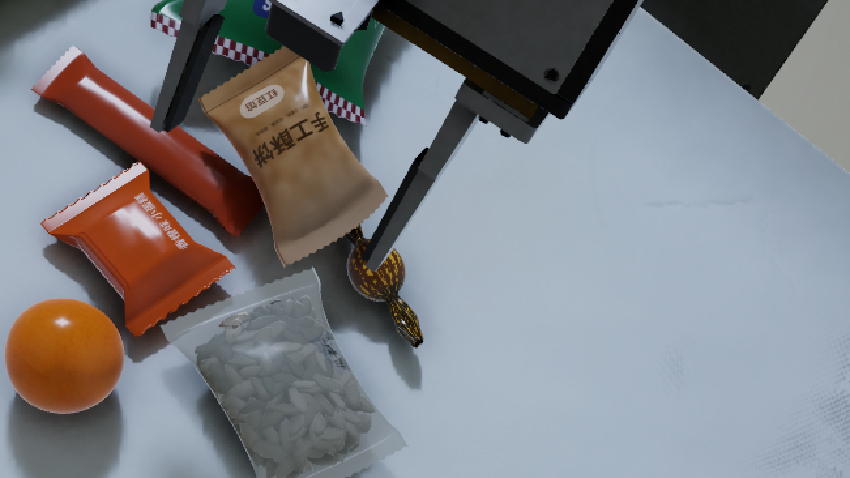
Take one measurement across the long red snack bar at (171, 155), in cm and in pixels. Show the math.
Real span ~ 11.3 cm
Edges: (51, 66), (253, 216)
Apparent span = sqrt((253 - 51)**2 + (216 - 66)**2) = 252 px
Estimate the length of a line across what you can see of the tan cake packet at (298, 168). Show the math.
Real span ~ 8.4 cm
Edges: (242, 73), (339, 237)
Apparent span = sqrt((339 - 242)**2 + (237 - 73)**2) = 191 px
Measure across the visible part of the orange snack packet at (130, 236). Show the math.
Real span ~ 6.5 cm
Edges: (92, 190), (185, 302)
Apparent span = sqrt((185 - 92)**2 + (302 - 190)**2) = 146 px
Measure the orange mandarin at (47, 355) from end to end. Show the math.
Real span ~ 4.6 cm
Edges: (3, 355), (123, 355)
Apparent span = 123 - 3 = 120 px
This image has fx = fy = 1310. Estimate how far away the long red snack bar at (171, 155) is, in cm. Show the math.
Distance = focal length * real span / apparent span = 1310 * 11.3 / 252 = 58.7 cm
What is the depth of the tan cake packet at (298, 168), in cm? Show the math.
Distance = focal length * real span / apparent span = 1310 * 8.4 / 191 = 57.6 cm
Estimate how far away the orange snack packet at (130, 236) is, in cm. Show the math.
Distance = focal length * real span / apparent span = 1310 * 6.5 / 146 = 58.3 cm
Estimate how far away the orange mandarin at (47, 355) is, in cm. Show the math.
Distance = focal length * real span / apparent span = 1310 * 4.6 / 120 = 50.2 cm
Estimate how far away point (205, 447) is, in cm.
54.0
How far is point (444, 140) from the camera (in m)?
0.42
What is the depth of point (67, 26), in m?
0.59
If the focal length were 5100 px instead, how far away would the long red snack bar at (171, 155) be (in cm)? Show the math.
Distance = focal length * real span / apparent span = 5100 * 11.3 / 252 = 228.7 cm
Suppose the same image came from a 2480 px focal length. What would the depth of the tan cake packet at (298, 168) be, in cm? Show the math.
Distance = focal length * real span / apparent span = 2480 * 8.4 / 191 = 109.1 cm
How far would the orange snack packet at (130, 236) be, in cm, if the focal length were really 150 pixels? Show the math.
Distance = focal length * real span / apparent span = 150 * 6.5 / 146 = 6.7 cm
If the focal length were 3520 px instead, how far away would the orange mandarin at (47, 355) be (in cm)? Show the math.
Distance = focal length * real span / apparent span = 3520 * 4.6 / 120 = 134.9 cm
